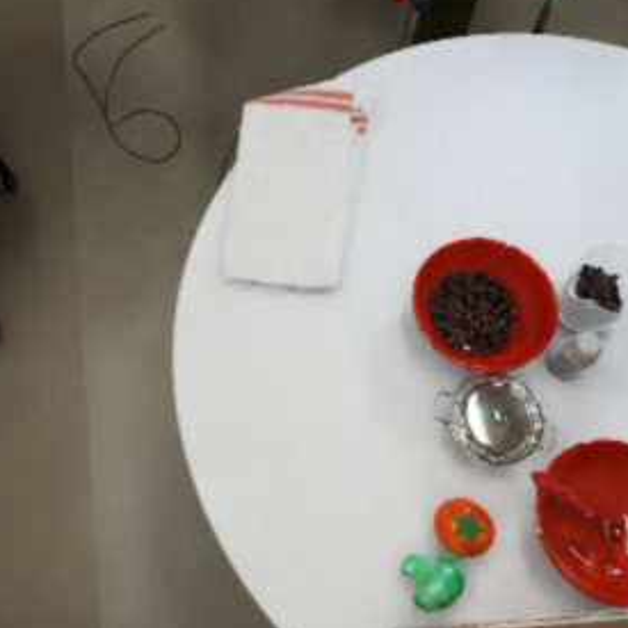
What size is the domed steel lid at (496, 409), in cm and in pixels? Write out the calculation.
Real span ≈ 10.1 cm
Endpoints: (496, 372), (496, 465)
Span in pixels = 465 − 372 = 93 px
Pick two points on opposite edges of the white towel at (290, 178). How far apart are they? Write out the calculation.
Real span ≈ 15.8 cm
Endpoints: (235, 169), (355, 189)
Span in pixels = √((355 − 235)² + (189 − 169)²) = 122 px
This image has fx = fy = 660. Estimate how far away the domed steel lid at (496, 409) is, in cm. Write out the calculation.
Depth = focal length × real span / span in pixels = 660 × 10.1 / 93 = 71.7 cm
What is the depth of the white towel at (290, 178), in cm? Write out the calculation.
Depth = focal length × real span / span in pixels = 660 × 15.8 / 122 = 85.5 cm
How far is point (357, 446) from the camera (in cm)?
74.3
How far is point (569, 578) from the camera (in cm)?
63.8
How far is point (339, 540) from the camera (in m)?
0.709
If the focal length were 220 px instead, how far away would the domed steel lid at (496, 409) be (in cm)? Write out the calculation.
Depth = focal length × real span / span in pixels = 220 × 10.1 / 93 = 23.9 cm
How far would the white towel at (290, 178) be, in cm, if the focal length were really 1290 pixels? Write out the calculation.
Depth = focal length × real span / span in pixels = 1290 × 15.8 / 122 = 167.1 cm
